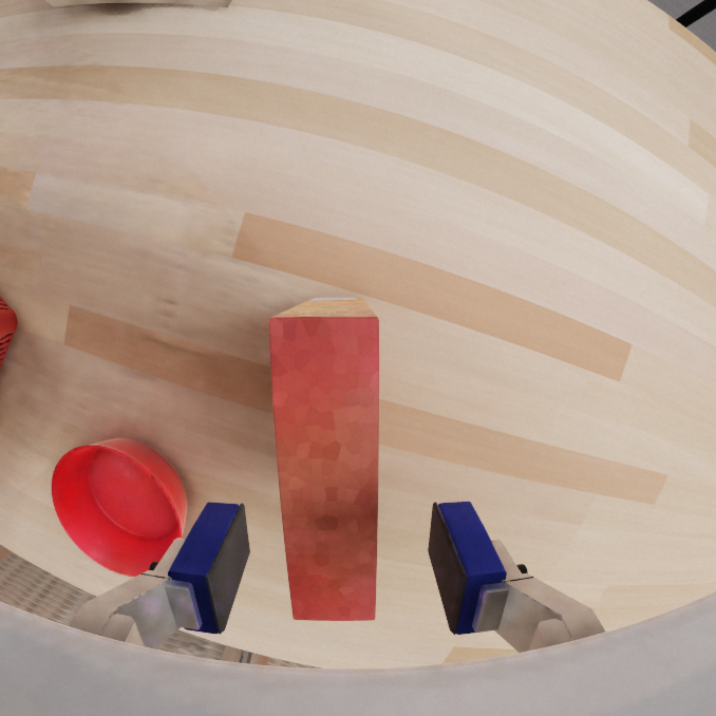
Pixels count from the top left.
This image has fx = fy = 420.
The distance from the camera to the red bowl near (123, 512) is 30.9 cm.
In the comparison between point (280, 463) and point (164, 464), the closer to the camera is point (280, 463).
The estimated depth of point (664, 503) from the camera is 33.2 cm.
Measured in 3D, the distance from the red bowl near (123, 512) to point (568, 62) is 54.0 cm.
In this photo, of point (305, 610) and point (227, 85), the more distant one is point (227, 85).
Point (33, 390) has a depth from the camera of 28.9 cm.
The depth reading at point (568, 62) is 25.5 cm.
